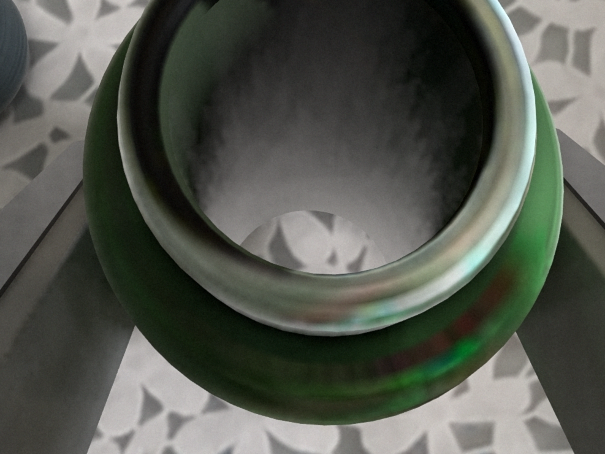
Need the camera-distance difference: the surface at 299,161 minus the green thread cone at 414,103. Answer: 0.045 meters
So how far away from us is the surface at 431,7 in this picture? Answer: 0.045 meters
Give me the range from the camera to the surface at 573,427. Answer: 0.062 meters
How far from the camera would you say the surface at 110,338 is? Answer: 0.073 meters
